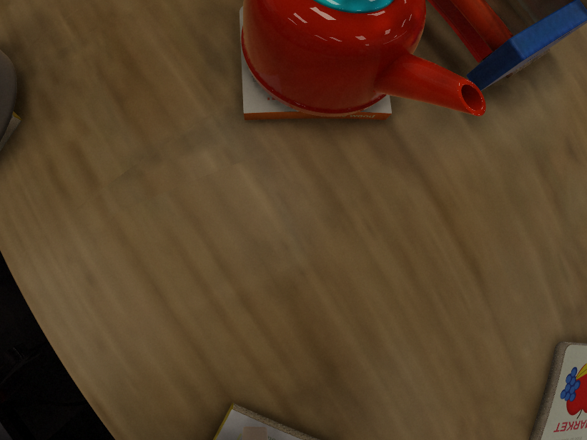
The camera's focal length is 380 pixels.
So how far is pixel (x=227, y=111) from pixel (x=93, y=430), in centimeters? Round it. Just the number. 56
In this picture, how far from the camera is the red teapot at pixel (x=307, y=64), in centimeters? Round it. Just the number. 18
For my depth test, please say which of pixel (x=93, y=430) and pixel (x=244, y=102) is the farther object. pixel (x=93, y=430)
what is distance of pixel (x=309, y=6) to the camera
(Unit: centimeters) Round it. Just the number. 16
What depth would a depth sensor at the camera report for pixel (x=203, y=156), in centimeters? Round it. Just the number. 25
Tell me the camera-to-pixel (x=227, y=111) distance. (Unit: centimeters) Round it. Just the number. 25
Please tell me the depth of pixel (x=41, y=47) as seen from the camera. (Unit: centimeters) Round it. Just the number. 24
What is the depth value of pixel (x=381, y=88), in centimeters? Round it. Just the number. 20
